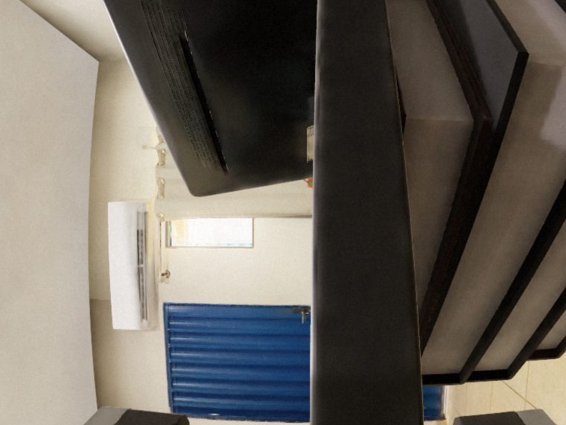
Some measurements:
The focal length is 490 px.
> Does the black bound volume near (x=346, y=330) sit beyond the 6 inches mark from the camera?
no
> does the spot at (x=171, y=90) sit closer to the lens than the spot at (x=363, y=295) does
no
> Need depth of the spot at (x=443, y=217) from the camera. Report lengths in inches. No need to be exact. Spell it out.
six inches
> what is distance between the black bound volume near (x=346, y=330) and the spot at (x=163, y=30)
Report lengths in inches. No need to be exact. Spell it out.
twenty inches
